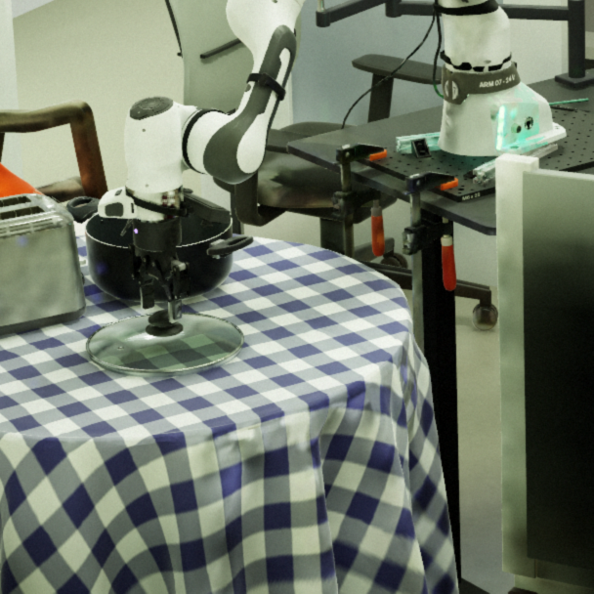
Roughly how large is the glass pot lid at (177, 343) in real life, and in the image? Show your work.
Physical size ≈ 24.7 cm
Endpoints: (85, 343), (243, 343)
Apparent size = 243 - 85 = 158 px
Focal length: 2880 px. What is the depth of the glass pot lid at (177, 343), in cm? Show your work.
Depth = focal length × physical size / apparent size = 2880 × 24.7 / 158 = 450.2 cm
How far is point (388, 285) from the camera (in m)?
4.72
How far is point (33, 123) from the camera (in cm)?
564.2
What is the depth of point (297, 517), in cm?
426.8
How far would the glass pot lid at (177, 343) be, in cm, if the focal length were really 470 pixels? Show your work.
Depth = focal length × physical size / apparent size = 470 × 24.7 / 158 = 73.5 cm
